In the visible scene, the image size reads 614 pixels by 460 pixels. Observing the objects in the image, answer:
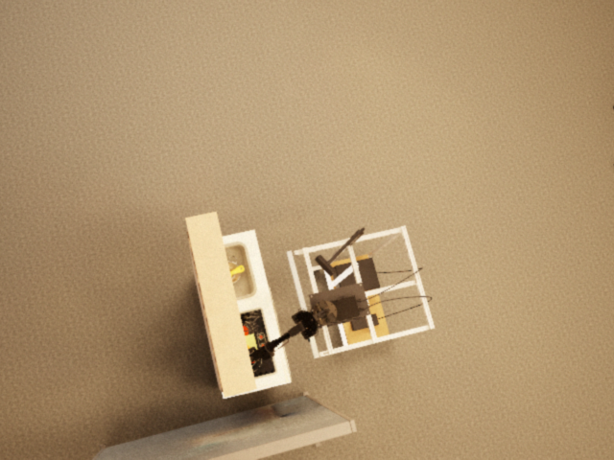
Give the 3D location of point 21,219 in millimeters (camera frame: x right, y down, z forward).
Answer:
(-1471, -52, 3302)

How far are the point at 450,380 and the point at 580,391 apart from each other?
0.73 meters

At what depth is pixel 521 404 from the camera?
3.45 metres

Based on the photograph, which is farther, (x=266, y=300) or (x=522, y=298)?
(x=522, y=298)

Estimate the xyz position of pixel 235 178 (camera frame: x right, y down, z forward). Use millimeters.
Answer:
(-391, -280, 3516)

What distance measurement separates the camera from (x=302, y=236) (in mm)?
3494

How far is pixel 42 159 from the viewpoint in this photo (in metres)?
3.39

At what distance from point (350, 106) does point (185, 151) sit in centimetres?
97.8

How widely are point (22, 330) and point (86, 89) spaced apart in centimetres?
132.6

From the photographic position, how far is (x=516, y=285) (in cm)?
360.4

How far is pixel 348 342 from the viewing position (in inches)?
130.21

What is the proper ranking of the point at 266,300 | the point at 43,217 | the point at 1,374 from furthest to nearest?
the point at 43,217, the point at 1,374, the point at 266,300

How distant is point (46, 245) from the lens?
3.29 meters

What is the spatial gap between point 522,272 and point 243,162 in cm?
167.5

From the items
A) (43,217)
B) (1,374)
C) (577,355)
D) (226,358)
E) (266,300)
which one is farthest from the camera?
(577,355)

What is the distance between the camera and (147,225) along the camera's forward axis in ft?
11.11

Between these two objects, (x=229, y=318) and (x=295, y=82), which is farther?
(x=295, y=82)

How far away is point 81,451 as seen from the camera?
3.09m

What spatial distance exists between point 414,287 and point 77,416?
72.78 inches

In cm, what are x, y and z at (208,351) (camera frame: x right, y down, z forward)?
(-50.2, 62.0, 328.3)

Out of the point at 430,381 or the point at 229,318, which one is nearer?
the point at 229,318

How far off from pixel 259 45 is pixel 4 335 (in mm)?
2081

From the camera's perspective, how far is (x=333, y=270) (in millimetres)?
2389
